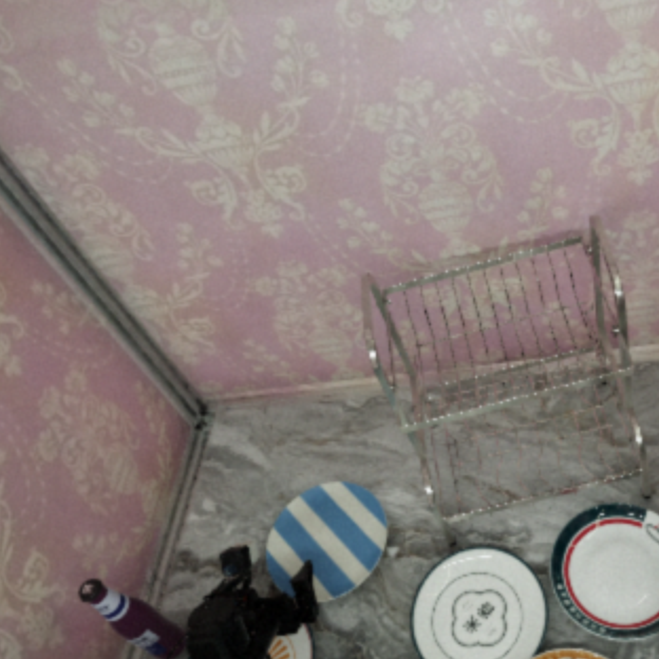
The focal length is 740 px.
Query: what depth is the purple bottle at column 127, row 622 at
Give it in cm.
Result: 108.6
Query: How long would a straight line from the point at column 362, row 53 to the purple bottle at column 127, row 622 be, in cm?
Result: 82.2
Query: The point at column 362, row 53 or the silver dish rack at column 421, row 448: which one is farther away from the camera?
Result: silver dish rack at column 421, row 448
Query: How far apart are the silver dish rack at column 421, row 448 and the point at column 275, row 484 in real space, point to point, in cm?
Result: 36.1
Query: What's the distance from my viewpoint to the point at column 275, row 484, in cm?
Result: 132.7
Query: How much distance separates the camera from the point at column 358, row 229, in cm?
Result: 113.7
